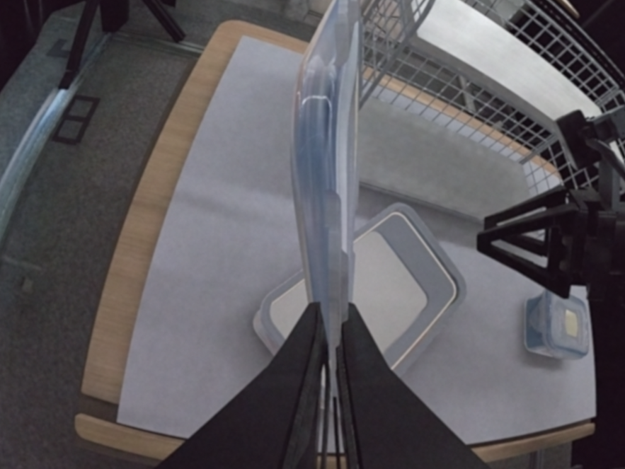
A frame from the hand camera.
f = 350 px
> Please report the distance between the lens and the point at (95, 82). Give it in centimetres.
96.4 cm
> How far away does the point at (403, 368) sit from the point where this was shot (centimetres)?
27.7 cm
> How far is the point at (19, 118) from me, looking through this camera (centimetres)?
82.0 cm
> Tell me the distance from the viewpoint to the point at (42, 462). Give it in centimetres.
55.2 cm
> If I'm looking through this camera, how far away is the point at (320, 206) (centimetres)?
7.4 cm
